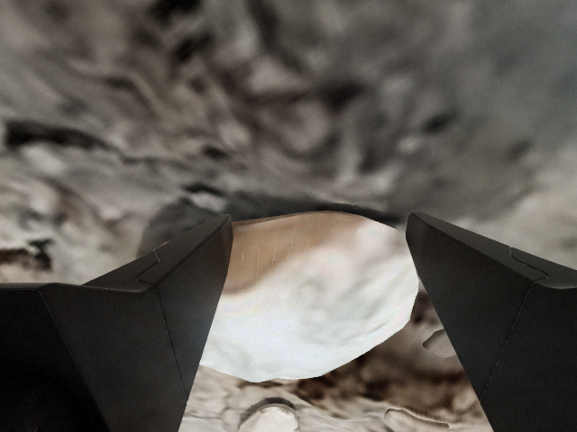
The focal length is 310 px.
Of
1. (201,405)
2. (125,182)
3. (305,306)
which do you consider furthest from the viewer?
(201,405)

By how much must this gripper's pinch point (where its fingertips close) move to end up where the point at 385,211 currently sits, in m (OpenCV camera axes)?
(0.026, -0.006, 0.005)

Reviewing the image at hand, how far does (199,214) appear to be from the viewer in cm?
15.0

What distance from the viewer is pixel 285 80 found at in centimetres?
7.8

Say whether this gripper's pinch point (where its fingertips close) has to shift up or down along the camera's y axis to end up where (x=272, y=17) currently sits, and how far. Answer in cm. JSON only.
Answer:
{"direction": "up", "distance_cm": 5.0}

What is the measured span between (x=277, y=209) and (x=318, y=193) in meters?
0.029

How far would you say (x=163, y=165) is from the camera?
13.0 centimetres

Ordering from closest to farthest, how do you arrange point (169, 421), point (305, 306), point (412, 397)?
point (169, 421), point (305, 306), point (412, 397)

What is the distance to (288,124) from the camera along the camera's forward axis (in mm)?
86

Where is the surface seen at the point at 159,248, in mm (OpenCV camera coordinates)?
(-33, 8, 77)

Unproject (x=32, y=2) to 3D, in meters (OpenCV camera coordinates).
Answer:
(-0.067, -0.056, 0.079)

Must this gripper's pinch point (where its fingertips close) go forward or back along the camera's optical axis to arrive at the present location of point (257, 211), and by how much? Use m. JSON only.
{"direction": "forward", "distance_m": 0.030}

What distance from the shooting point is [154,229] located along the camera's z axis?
153mm

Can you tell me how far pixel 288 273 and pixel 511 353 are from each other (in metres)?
0.068

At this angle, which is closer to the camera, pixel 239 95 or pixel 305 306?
pixel 239 95

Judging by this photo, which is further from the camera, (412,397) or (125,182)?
(412,397)

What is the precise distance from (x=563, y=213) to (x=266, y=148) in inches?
4.56

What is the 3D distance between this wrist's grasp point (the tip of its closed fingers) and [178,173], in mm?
67

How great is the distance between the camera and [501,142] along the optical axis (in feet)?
0.324

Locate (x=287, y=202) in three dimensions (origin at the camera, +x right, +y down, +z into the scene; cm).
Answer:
(-0.1, -0.6, 12.7)

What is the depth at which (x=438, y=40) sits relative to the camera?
0.255 ft

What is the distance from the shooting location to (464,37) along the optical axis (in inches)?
3.12

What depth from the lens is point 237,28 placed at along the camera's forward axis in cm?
7.4

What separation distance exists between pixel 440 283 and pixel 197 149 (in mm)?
98

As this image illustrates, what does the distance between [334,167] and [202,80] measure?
0.154ft

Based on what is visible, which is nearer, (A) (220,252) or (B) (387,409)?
(A) (220,252)
